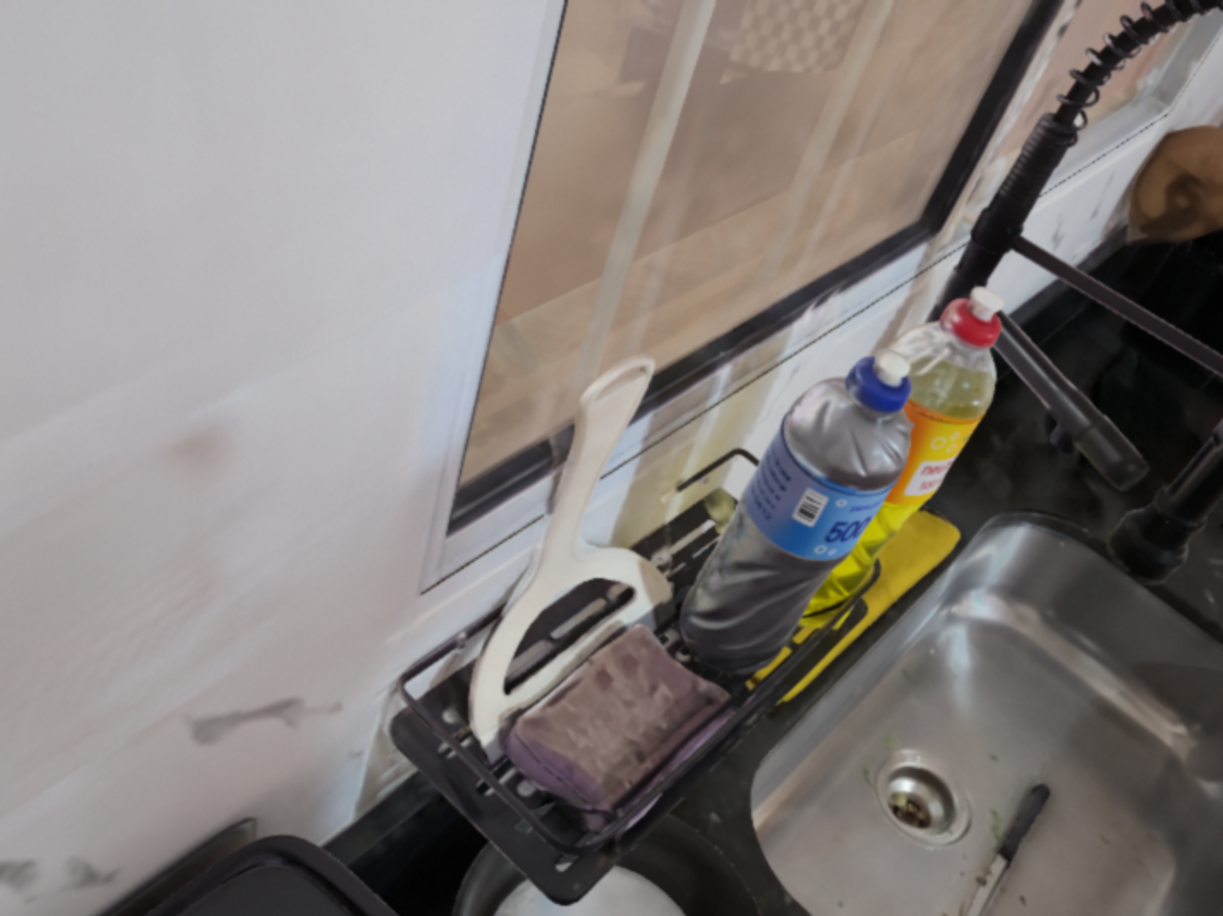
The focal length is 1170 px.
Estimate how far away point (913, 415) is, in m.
0.605
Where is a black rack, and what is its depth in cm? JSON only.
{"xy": [451, 771], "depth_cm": 60.0}
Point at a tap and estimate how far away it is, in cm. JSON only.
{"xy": [1138, 554], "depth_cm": 82.6}
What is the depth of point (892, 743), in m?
1.145
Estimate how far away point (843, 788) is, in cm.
109.0
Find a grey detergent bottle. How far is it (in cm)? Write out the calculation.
Position in the image: (825, 479)
Opposite edges: (750, 478), (857, 540)
Apparent size = sqrt((857 - 750)^2 + (540 - 478)^2) = 124 px
Real size ≈ 6.4 cm
Distance from the camera = focal length * real size / apparent size = 1170 * 6.4 / 124 = 60.4 cm
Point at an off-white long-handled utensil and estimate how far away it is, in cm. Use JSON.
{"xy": [575, 491], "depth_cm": 58.8}
